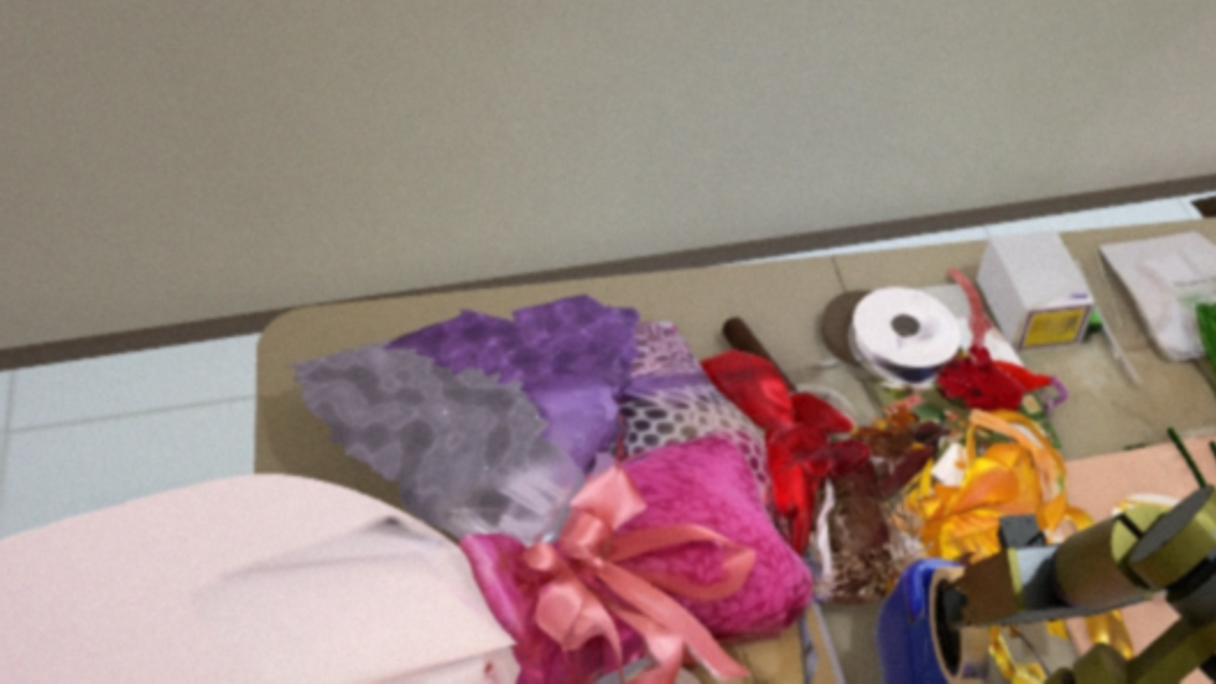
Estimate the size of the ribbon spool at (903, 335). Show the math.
True size ≈ 11.5 cm
Endpoints: (855, 311), (952, 360)
Size in the image = √((952 − 855)² + (360 − 311)²) = 109 px
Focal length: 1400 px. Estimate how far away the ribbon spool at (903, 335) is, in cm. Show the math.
Distance from the camera = focal length × true size ÷ size in the image = 1400 × 11.5 ÷ 109 = 147.7 cm
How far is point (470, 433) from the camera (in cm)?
126.4
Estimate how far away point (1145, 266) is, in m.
1.619
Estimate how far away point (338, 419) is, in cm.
127.0
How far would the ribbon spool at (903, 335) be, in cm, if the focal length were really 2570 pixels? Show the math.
Distance from the camera = focal length × true size ÷ size in the image = 2570 × 11.5 ÷ 109 = 271.1 cm
